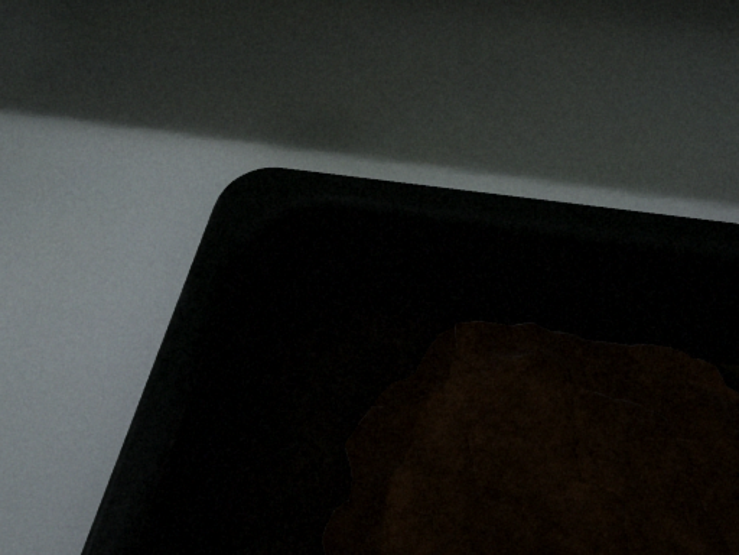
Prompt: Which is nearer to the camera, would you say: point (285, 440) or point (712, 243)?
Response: That would be point (712, 243).

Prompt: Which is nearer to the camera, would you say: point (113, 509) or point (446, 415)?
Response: That would be point (113, 509).

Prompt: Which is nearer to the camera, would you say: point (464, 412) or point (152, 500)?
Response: That would be point (152, 500).

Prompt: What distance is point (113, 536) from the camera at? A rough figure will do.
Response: Maybe 14 cm.

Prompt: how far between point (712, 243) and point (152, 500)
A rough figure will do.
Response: Around 12 cm.

